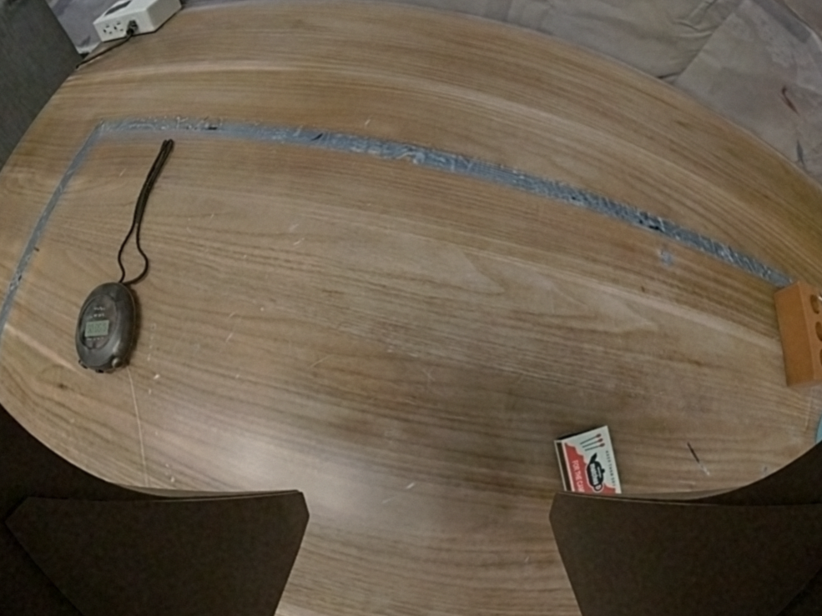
**What is the remaining forward travel for the fingers to reach the orange brown block at x=809, y=358, in millimeters?**
Approx. 139 millimetres

**Is the spot at pixel x=540, y=581 positioned less than 300 millimetres from the arm's fingertips?**
Yes

**Homework: given the wrist camera view, must the robot's hand move up or down to point directly at the spot at pixel x=143, y=211?**
Up

**Do I correct left or right to get aligned with the orange brown block at x=809, y=358?**
Right

**How far off is the spot at pixel x=577, y=480 from the hand's fingertips, in millimeters?**
Approx. 158 millimetres

**How far must the end effector move forward until its tips are level with the spot at pixel x=143, y=211, in millimeters?**
Approx. 203 millimetres

**Operator check: the spot at pixel x=143, y=211 left or right of TCP?**
Left

